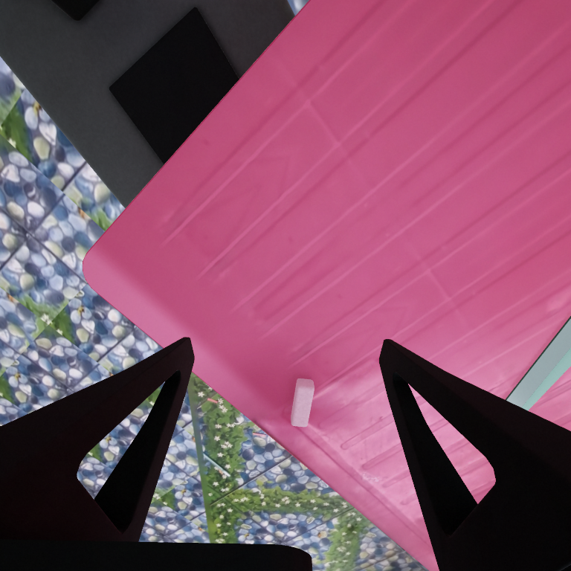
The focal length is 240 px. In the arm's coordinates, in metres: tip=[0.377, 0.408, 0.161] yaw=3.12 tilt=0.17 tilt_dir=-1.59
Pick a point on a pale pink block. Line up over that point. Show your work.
Pale pink block: at (299, 406)
Spot straight below the gripper: (287, 283)
Gap right in the image ≈ 0.013 m
Gap up in the image ≈ -0.121 m
Image right, in the arm's axes = (cos(yaw), sin(yaw)) = (cos(3.12), sin(3.12)) = (-1.000, 0.022)
Image up, in the arm's axes = (-sin(yaw), cos(yaw)) = (-0.022, -1.000)
Move = gap right * image right + gap up * image up = 0.013 * (-1.000, 0.022) + (-0.121) * (-0.022, -1.000) = (-0.010, 0.121) m
New position = tip + move = (0.377, 0.408) + (-0.010, 0.121) = (0.367, 0.529) m
Length of the move = sqrt((-0.010)^2 + 0.121^2) = 0.121 m
Lined up already (within 0.02 m)? 0.121 >= 0.02, so no
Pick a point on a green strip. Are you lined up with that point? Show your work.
Green strip: at (555, 374)
Spot straight below the gripper: (287, 283)
Gap right in the image ≈ 0.260 m
Gap up in the image ≈ -0.089 m
Image right, in the arm's axes = (cos(yaw), sin(yaw)) = (cos(3.12), sin(3.12)) = (-1.000, 0.022)
Image up, in the arm's axes = (-sin(yaw), cos(yaw)) = (-0.022, -1.000)
Move = gap right * image right + gap up * image up = 0.260 * (-1.000, 0.022) + (-0.089) * (-0.022, -1.000) = (-0.258, 0.095) m
New position = tip + move = (0.377, 0.408) + (-0.258, 0.095) = (0.119, 0.503) m
Length of the move = sqrt((-0.258)^2 + 0.095^2) = 0.275 m
Lined up (within 0.02 m)? 0.275 >= 0.02, so no
